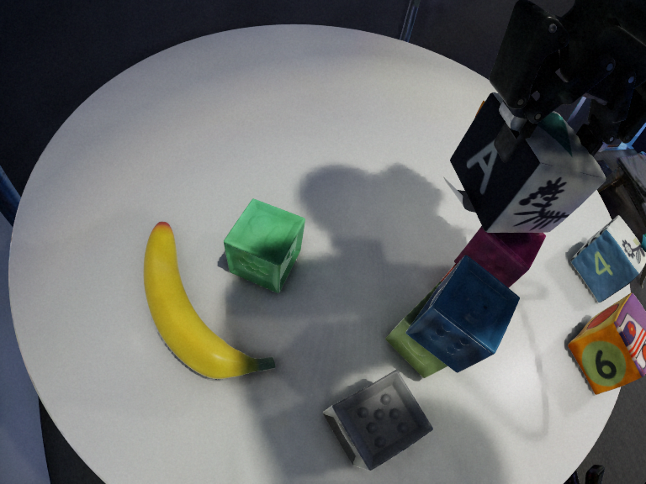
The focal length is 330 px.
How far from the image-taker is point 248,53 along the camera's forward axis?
58.7 cm

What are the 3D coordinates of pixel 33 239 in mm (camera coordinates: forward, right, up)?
(296, -349, 4)

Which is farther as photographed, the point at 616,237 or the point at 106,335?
the point at 616,237

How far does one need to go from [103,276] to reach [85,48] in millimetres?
782

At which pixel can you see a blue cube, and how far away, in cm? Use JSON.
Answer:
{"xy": [475, 335], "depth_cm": 19.2}

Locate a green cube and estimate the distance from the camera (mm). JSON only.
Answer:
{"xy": [264, 254], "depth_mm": 270}

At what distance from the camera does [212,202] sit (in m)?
0.360

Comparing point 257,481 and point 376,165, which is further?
point 376,165

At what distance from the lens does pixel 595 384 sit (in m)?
0.273

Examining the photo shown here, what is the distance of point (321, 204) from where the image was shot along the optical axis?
378mm

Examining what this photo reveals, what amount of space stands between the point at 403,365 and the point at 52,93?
109.9cm

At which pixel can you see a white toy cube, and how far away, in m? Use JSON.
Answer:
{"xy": [553, 183], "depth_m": 0.180}

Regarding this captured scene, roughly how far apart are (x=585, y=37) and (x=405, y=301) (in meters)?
0.273

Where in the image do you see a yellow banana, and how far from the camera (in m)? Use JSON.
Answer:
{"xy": [232, 362], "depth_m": 0.238}

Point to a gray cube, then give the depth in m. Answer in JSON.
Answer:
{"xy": [380, 425], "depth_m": 0.206}

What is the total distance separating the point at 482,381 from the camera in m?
0.280

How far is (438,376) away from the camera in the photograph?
0.280 meters

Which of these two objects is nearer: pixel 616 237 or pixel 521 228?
pixel 521 228

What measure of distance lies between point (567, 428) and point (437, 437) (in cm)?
16.6

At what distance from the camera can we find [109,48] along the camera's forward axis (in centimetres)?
67.3

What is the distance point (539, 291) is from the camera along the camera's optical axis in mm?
349

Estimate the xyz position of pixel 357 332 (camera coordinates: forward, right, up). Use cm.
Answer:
(29.7, 3.1, -8.3)
